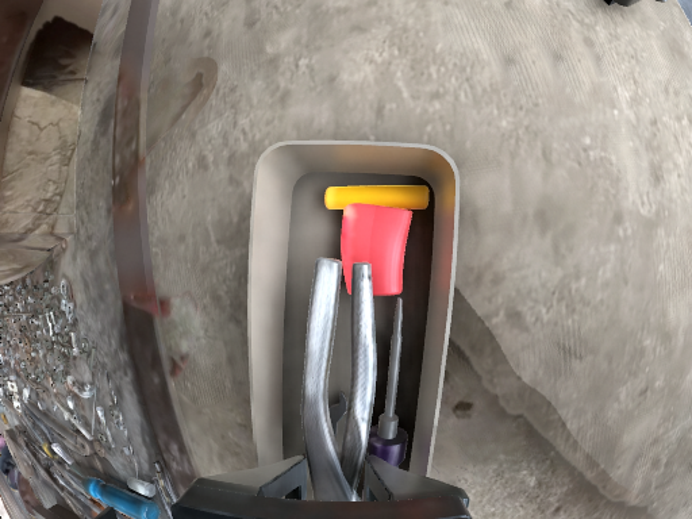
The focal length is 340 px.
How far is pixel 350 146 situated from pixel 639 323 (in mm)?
167

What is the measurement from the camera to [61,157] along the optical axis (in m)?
0.219

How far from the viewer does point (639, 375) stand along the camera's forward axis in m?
0.123

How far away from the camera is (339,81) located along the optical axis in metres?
0.163

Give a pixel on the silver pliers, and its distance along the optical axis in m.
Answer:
(320,443), 0.125 m

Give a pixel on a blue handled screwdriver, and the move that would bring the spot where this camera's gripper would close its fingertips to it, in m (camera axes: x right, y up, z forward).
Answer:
(135, 503), offset (-0.192, -0.134, 0.080)

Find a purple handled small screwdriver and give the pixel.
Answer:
(387, 433)

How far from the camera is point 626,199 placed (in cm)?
12.5

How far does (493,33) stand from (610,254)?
0.420 feet

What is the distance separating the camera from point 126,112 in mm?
208

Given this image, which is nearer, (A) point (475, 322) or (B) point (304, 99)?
(A) point (475, 322)

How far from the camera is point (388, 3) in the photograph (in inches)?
6.02

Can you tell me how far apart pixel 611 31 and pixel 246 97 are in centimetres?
22.4

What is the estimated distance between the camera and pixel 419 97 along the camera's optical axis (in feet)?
0.497

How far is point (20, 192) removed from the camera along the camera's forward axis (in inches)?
7.03

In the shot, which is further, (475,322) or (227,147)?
(227,147)

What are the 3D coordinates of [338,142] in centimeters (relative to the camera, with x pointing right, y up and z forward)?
(-0.3, 4.3, 11.9)

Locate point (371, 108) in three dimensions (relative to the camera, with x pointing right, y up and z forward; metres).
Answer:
(0.013, 0.076, 0.159)

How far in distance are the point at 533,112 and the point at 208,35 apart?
21.4 cm
